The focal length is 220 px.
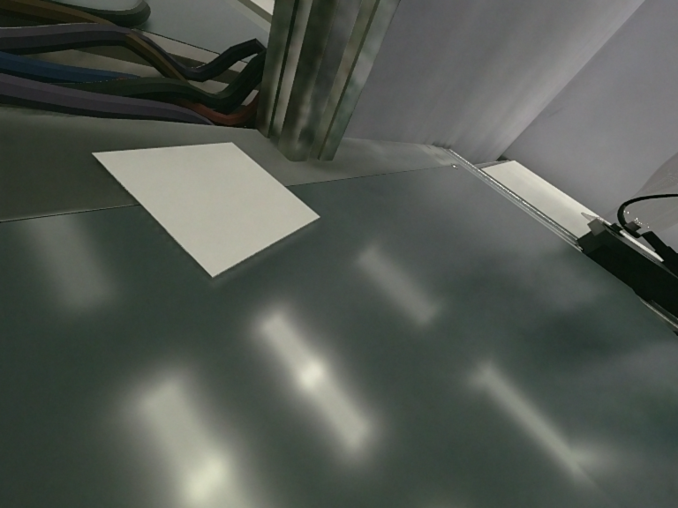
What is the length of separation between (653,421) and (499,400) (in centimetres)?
8.3

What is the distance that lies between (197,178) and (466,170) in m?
0.29

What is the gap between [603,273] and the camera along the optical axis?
209 millimetres

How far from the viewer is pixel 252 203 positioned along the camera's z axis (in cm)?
6.8

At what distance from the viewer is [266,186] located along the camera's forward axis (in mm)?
76

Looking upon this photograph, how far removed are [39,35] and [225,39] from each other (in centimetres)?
20.1

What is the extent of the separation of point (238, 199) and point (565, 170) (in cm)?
113.7

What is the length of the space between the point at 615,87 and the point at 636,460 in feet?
3.63

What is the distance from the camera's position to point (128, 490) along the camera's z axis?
2.7 cm

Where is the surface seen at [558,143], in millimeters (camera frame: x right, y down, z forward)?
(767, -387, 782)

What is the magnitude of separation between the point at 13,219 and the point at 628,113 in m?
1.20

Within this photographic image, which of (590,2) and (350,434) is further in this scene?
(590,2)

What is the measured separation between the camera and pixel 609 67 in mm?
666

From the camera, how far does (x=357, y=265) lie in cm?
7.3

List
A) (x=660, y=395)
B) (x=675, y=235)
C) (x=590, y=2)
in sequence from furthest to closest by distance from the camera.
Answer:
(x=675, y=235)
(x=590, y=2)
(x=660, y=395)

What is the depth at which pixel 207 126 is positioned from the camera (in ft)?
0.29

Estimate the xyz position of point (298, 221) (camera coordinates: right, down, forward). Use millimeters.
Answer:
(-13, -10, 71)

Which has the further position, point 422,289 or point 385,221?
point 385,221

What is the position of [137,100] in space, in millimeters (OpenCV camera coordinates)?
(-66, -50, 73)

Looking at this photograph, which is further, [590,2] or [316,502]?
[590,2]

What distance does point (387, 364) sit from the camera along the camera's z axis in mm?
54

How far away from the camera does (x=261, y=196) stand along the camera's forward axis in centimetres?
7.2

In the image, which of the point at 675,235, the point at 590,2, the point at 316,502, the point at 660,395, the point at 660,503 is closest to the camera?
the point at 316,502
